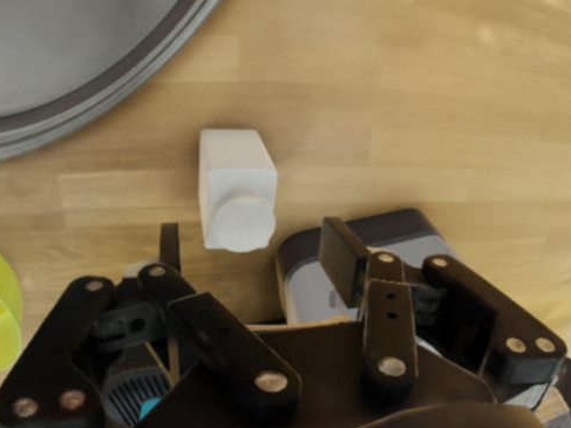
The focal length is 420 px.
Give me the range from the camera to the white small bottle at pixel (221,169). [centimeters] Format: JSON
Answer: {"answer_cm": 18.9}
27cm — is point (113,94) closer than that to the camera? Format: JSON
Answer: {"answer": true}
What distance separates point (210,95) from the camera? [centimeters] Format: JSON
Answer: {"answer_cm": 22.3}
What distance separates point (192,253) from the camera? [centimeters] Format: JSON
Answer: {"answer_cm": 27.8}
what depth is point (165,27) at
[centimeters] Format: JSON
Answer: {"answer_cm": 19.1}
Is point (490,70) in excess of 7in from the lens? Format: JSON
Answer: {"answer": true}
